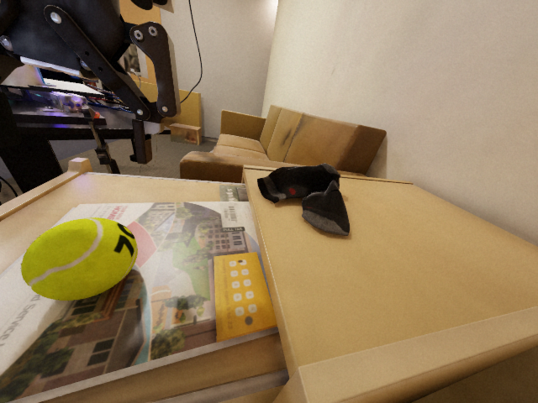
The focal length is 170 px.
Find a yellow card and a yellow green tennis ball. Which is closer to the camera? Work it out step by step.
Yellow card: pixel (252, 305), depth ≈ 16.5 cm
Yellow green tennis ball: pixel (94, 268), depth ≈ 12.8 cm
Depths: 12.8 < 16.5
Closer to the camera: yellow green tennis ball
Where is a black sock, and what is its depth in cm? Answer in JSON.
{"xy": [286, 181], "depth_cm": 32.6}
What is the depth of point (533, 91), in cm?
34.5
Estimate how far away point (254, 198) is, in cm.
29.1
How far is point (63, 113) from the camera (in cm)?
42.6
